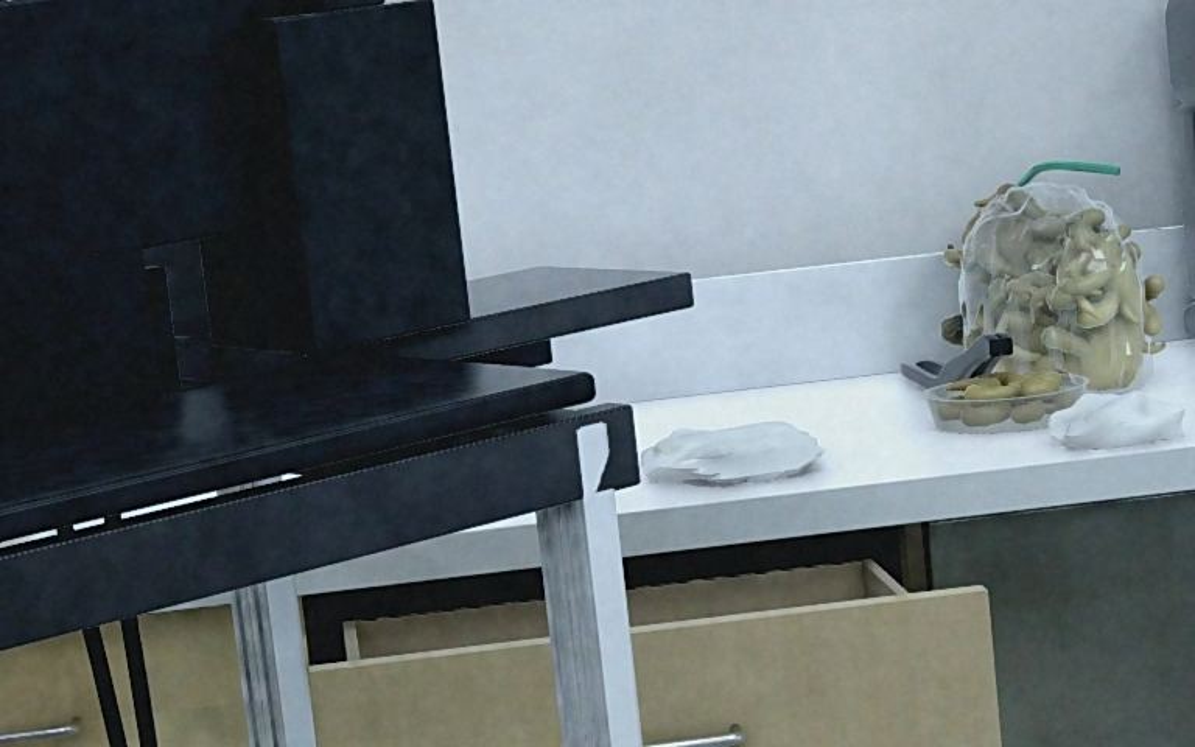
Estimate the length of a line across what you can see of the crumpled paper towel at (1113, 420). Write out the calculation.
Actual span ≈ 10.5 cm
Endpoints: (1047, 424), (1183, 416)
Span in the image = √((1183 - 1047)² + (424 - 416)²) = 136 px
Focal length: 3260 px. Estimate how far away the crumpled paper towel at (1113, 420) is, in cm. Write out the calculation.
Depth = focal length · actual span / span in the image = 3260 · 10.5 / 136 = 251.7 cm
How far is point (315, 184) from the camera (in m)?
1.646
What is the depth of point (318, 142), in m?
1.646
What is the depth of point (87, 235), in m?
1.599
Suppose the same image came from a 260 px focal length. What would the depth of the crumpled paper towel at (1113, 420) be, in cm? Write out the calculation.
Depth = focal length · actual span / span in the image = 260 · 10.5 / 136 = 20.1 cm
